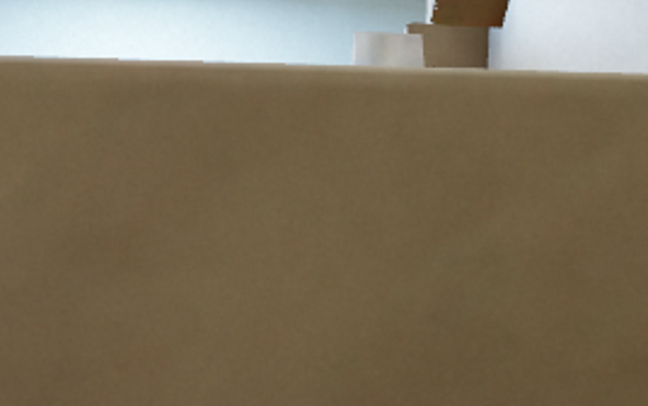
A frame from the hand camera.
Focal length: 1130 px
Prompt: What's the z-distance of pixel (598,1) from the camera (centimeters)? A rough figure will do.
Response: 98 cm

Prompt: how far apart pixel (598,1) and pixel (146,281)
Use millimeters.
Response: 910 mm

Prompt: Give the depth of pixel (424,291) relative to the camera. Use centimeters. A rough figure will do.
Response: 13 cm

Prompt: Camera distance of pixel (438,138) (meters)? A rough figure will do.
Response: 0.13 m

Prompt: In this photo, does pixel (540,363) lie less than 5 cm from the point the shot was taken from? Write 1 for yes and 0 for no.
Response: 0

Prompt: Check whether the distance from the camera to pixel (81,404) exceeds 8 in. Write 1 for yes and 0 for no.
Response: 0

